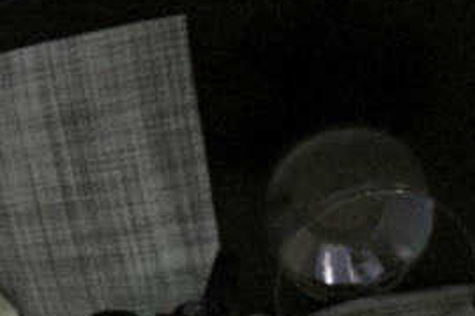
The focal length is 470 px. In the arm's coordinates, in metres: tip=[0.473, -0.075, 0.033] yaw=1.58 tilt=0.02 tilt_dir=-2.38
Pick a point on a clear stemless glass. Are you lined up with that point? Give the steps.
Clear stemless glass: pixel (362, 270)
Where the gripper would land: (333, 200)
Gap right in the image ~ 0.017 m
Gap up in the image ~ -0.034 m
Image right, in the arm's axes = (cos(yaw), sin(yaw)) = (cos(1.58), sin(1.58)) = (-0.009, 1.000)
Image up, in the arm's axes = (-sin(yaw), cos(yaw)) = (-1.000, -0.009)
Move = gap right * image right + gap up * image up = 0.017 * (-0.009, 1.000) + (-0.034) * (-1.000, -0.009) = (0.034, 0.017) m
Goal = tip + move = (0.473, -0.075) + (0.034, 0.017) = (0.507, -0.058) m
Length of the move = sqrt(0.034**2 + 0.017**2) = 0.038 m
Lined up (within 0.02 m)? 0.038 >= 0.02, so no
